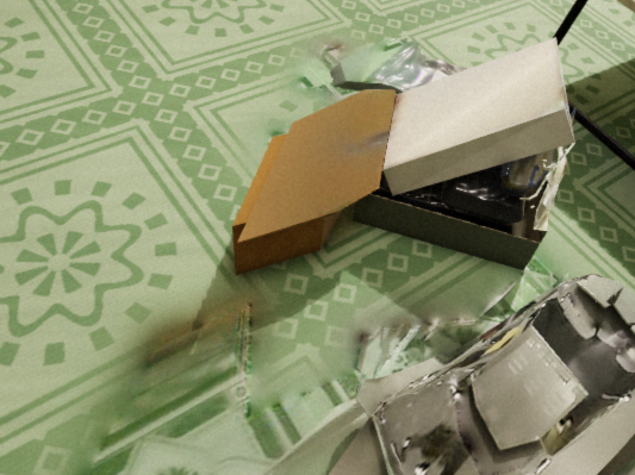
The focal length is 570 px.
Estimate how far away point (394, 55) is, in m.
0.837
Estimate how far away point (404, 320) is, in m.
0.678
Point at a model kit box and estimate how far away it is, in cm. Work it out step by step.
Position in the image: (424, 131)
Edges: (388, 141), (565, 90)
Size in the image = √((565 - 388)² + (141 - 90)²) = 184 px
True size ≈ 21.6 cm
Depth = focal length × true size / size in the image = 570 × 21.6 / 184 = 66.9 cm
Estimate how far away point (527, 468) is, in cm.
51.7
